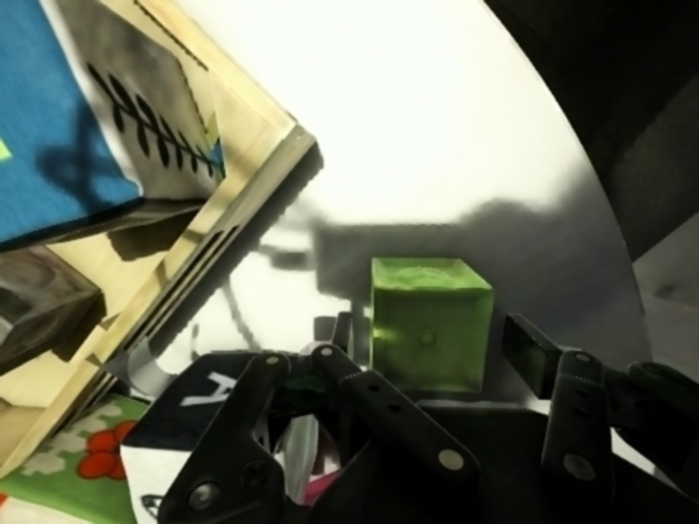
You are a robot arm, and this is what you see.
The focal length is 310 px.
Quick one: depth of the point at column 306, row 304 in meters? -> 0.201 meters
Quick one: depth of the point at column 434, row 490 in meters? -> 0.060 meters
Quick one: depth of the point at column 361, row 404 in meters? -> 0.081 meters
